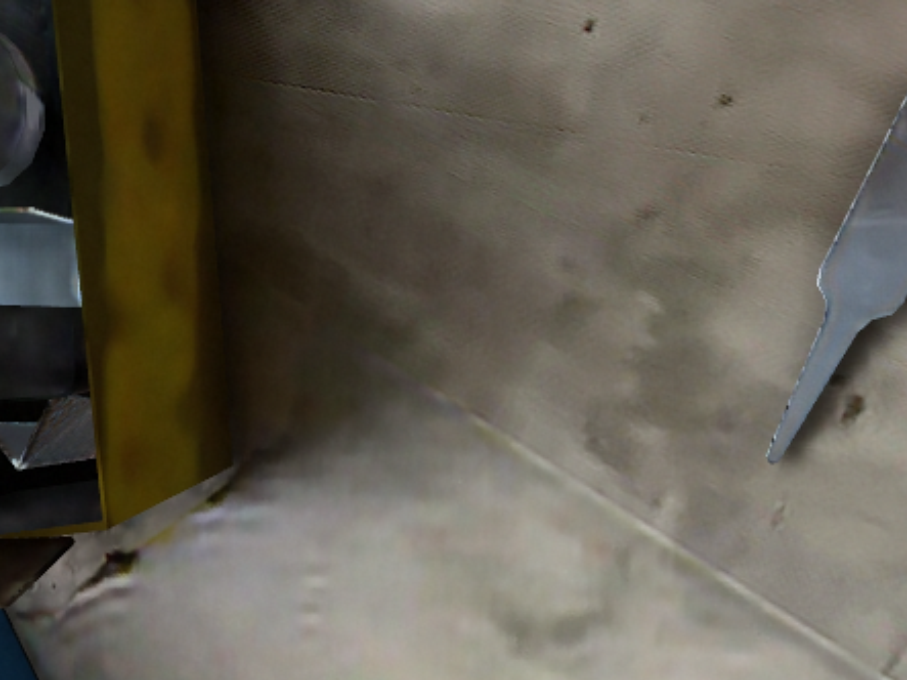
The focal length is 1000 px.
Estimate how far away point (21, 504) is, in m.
0.244
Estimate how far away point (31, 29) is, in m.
0.211
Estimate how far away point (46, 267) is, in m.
0.217
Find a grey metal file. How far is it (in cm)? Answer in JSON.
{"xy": [877, 246], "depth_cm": 20.0}
